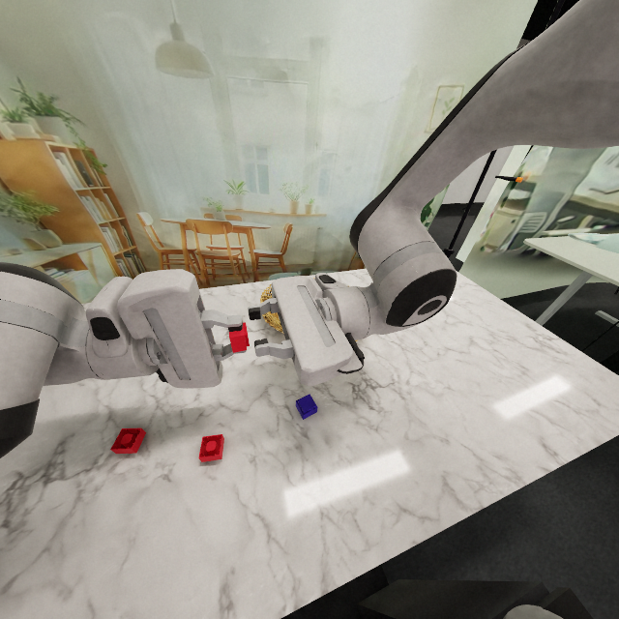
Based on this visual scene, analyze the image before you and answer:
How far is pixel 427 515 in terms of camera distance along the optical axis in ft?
1.101

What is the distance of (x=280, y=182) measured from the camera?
0.791 m

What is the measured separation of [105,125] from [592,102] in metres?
1.040

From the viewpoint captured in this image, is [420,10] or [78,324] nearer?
[78,324]

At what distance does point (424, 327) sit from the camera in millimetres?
650

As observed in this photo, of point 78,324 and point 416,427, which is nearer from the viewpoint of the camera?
point 78,324

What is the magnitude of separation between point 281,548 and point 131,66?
1096 millimetres

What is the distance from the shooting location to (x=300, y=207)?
0.859 m

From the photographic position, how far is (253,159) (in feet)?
2.432

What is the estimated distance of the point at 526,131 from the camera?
0.619 feet

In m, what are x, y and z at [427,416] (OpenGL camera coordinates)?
(0.236, -0.212, -0.451)

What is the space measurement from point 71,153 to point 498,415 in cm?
133.7

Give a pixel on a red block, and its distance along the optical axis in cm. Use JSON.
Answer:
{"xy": [241, 343], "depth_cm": 31.3}

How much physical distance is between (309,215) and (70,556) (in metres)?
0.960

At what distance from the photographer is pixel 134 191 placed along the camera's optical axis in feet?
2.642

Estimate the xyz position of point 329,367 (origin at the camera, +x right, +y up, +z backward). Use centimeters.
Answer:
(2.4, -6.8, -26.9)

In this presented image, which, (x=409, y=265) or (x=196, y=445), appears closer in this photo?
(x=409, y=265)

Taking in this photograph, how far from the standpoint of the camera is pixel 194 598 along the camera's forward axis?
267mm
